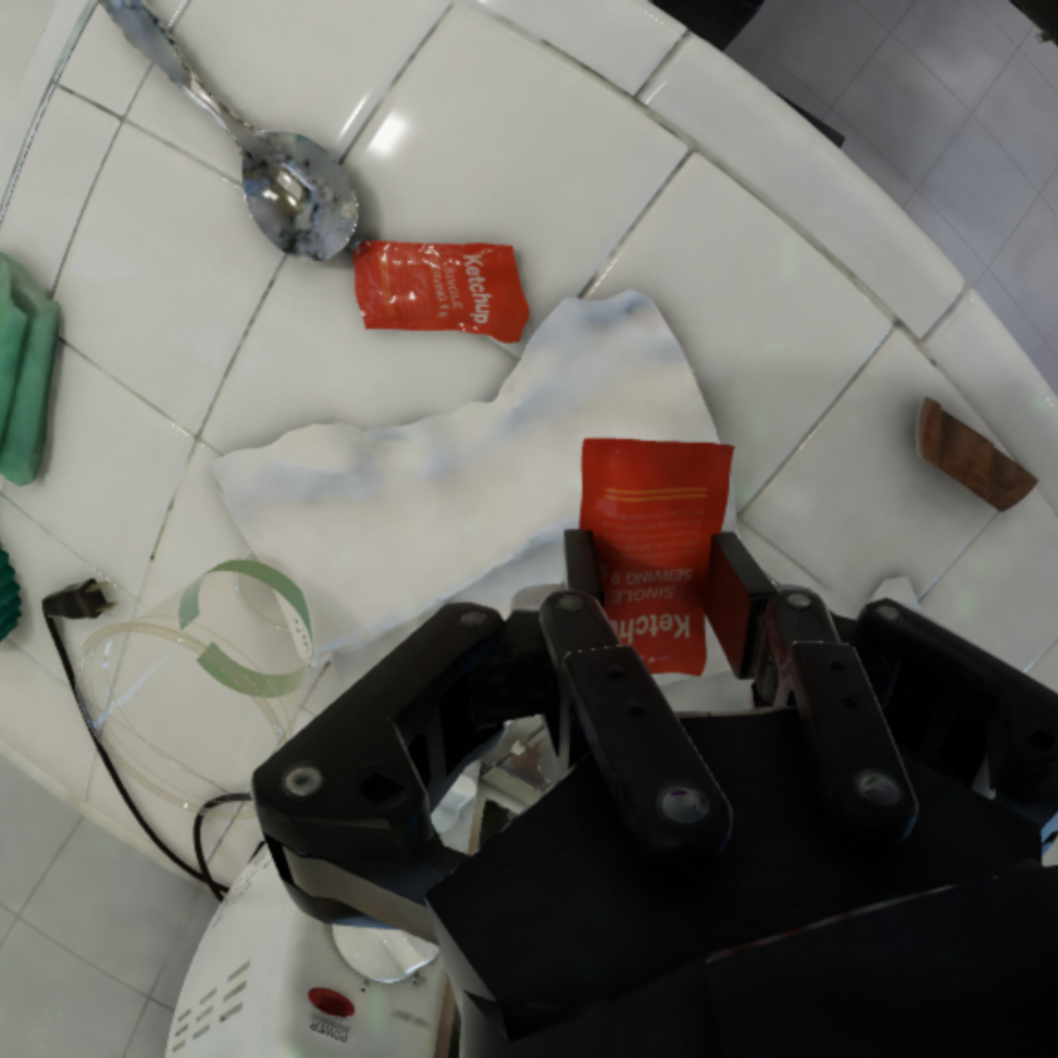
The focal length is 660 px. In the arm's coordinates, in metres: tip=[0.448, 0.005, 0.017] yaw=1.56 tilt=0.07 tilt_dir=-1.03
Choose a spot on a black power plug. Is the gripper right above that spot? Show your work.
Black power plug: pixel (65, 603)
Going straight down, the gripper lands at: (623, 456)
Error right in the image ~ -0.299 m
Error up in the image ~ -0.089 m
Image right, in the arm's axes = (cos(yaw), sin(yaw)) = (cos(1.56), sin(1.56)) = (0.011, 1.000)
Image up, in the arm's axes = (-sin(yaw), cos(yaw)) = (-1.000, 0.011)
Move = error right * image right + error up * image up = -0.299 * (0.011, 1.000) + (-0.089) * (-1.000, 0.011) = (0.086, -0.300) m
New position = tip + move = (0.448, 0.005) + (0.086, -0.300) = (0.534, -0.295) m
Distance to move = sqrt(0.086**2 + (-0.300)**2) = 0.312 m
Lined up (within 0.02 m)? 0.312 >= 0.02, so no
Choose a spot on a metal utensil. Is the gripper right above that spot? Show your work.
Metal utensil: pixel (303, 195)
Going straight down, the gripper lands at: (623, 456)
Error right in the image ~ -0.129 m
Error up in the image ~ 0.104 m
Image right, in the arm's axes = (cos(yaw), sin(yaw)) = (cos(1.56), sin(1.56)) = (0.011, 1.000)
Image up, in the arm's axes = (-sin(yaw), cos(yaw)) = (-1.000, 0.011)
Move = error right * image right + error up * image up = -0.129 * (0.011, 1.000) + 0.104 * (-1.000, 0.011) = (-0.105, -0.128) m
New position = tip + move = (0.448, 0.005) + (-0.105, -0.128) = (0.343, -0.123) m
Distance to move = sqrt((-0.105)**2 + (-0.128)**2) = 0.166 m
Lined up (within 0.02 m)? 0.166 >= 0.02, so no
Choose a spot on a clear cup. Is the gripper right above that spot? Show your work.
Clear cup: pixel (190, 667)
Going straight down, the gripper lands at: (623, 456)
Error right in the image ~ -0.190 m
Error up in the image ~ -0.093 m
Image right, in the arm's axes = (cos(yaw), sin(yaw)) = (cos(1.56), sin(1.56)) = (0.011, 1.000)
Image up, in the arm's axes = (-sin(yaw), cos(yaw)) = (-1.000, 0.011)
Move = error right * image right + error up * image up = -0.190 * (0.011, 1.000) + (-0.093) * (-1.000, 0.011) = (0.091, -0.191) m
New position = tip + move = (0.448, 0.005) + (0.091, -0.191) = (0.539, -0.186) m
Distance to move = sqrt(0.091**2 + (-0.191)**2) = 0.212 m
Lined up (within 0.02 m)? 0.212 >= 0.02, so no
